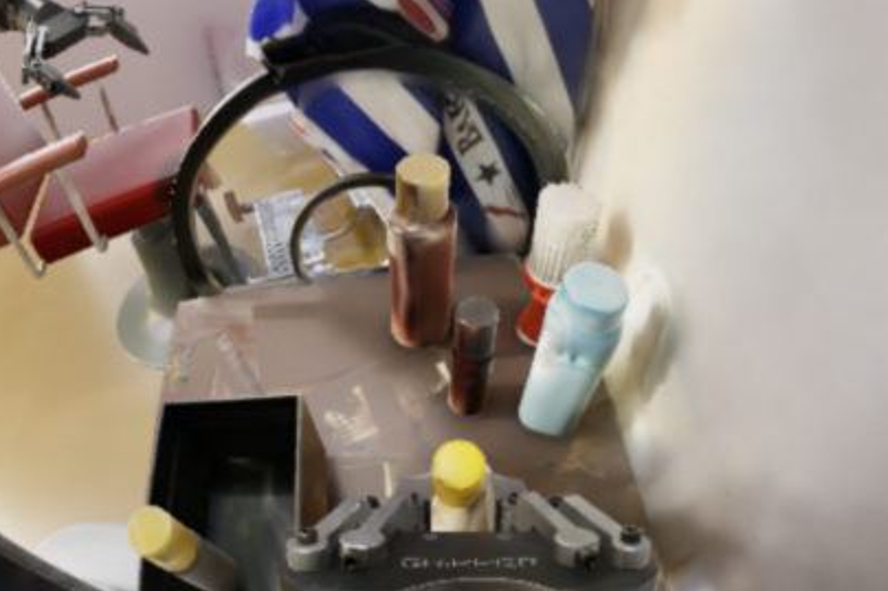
Relative to where the gripper currently aims, the reddish-brown bottle @ x=414, y=249 lies 0.028 m to the left and 0.124 m up.
Centering the claw on the light blue bottle @ x=550, y=387 means moving it 0.071 m to the right and 0.022 m up.
Along the tool axis, the light blue bottle @ x=550, y=387 sits beyond the tool tip by 0.140 m.
Only counting the approach direction, the reddish-brown bottle @ x=414, y=249 is forward of the fingertip plane by 0.154 m.
